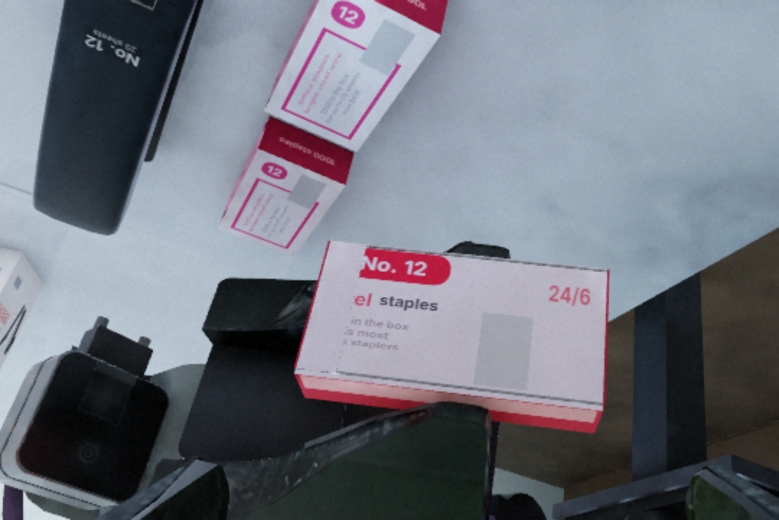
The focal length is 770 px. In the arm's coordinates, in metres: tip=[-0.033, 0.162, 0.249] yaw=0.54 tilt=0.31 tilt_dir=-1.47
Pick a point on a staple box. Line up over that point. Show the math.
Staple box: at (445, 335)
Where the gripper would land: above the picture
Gap right in the picture: about -0.007 m
Gap up in the picture: about -0.019 m
Picture right, in the arm's axes = (cos(yaw), sin(yaw)) = (cos(0.54), sin(0.54)) = (0.858, 0.514)
Picture up, in the arm's axes = (-sin(yaw), cos(yaw)) = (-0.514, 0.858)
Move = gap right * picture right + gap up * picture up = -0.007 * (0.858, 0.514) + (-0.019) * (-0.514, 0.858) = (0.004, -0.020) m
Goal = tip + move = (-0.033, 0.162) + (0.004, -0.020) = (-0.029, 0.142) m
Length of the move = sqrt(0.004^2 + (-0.020)^2) = 0.02040 m
Already lined up (within 0.02 m)? 0.02040 >= 0.02, so no
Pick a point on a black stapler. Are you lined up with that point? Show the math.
Black stapler: at (137, 52)
Where the gripper would land: above the picture
Gap right in the picture: about -0.108 m
Gap up in the picture: about -0.022 m
Picture right, in the arm's axes = (cos(yaw), sin(yaw)) = (cos(0.54), sin(0.54)) = (0.858, 0.514)
Picture up, in the arm's axes = (-sin(yaw), cos(yaw)) = (-0.514, 0.858)
Move = gap right * picture right + gap up * picture up = -0.108 * (0.858, 0.514) + (-0.022) * (-0.514, 0.858) = (-0.081, -0.074) m
Goal = tip + move = (-0.033, 0.162) + (-0.081, -0.074) = (-0.114, 0.088) m
Length of the move = sqrt((-0.081)^2 + (-0.074)^2) = 0.110 m
Lined up (within 0.02 m)? 0.110 >= 0.02, so no
